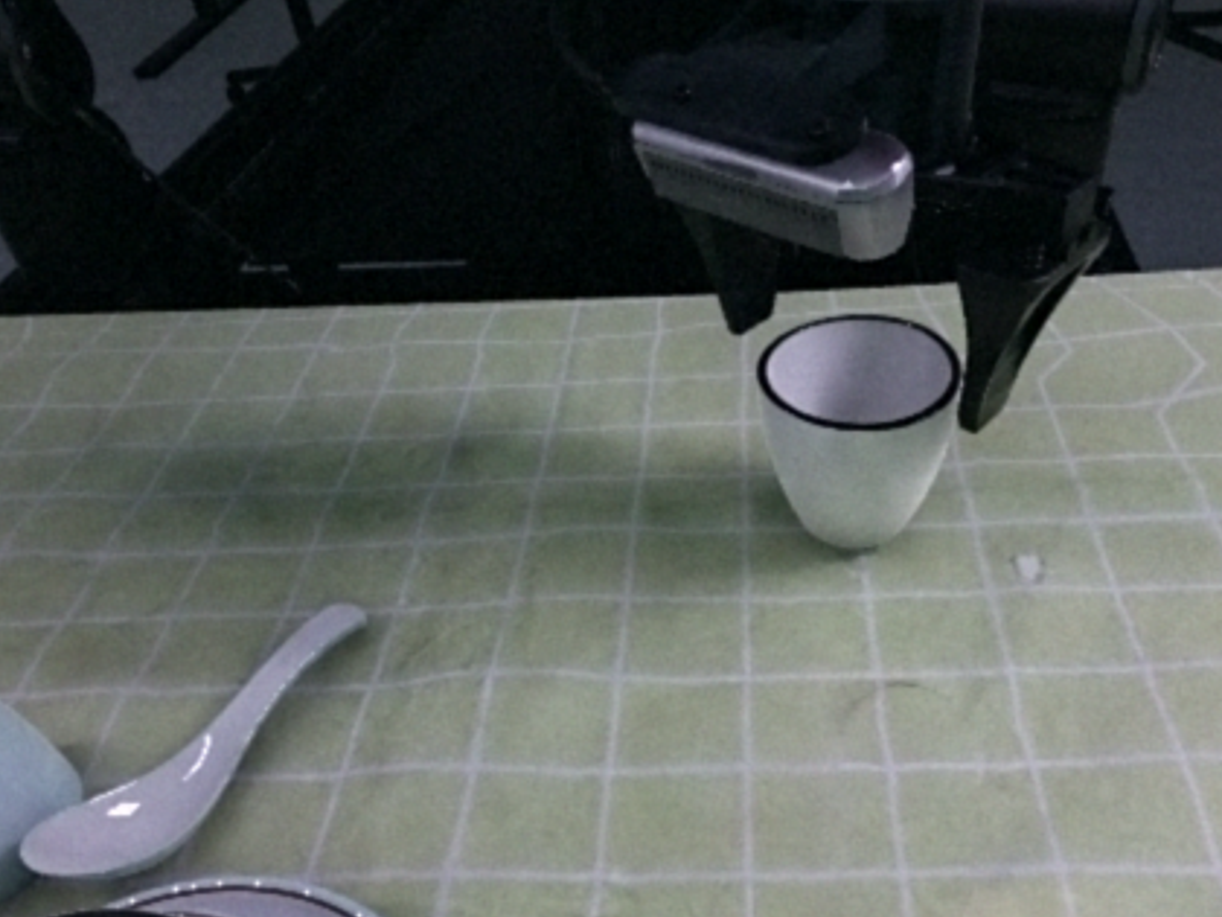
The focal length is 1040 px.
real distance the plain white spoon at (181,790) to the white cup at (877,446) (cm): 27
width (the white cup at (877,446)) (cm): 7
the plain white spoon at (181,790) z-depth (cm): 36
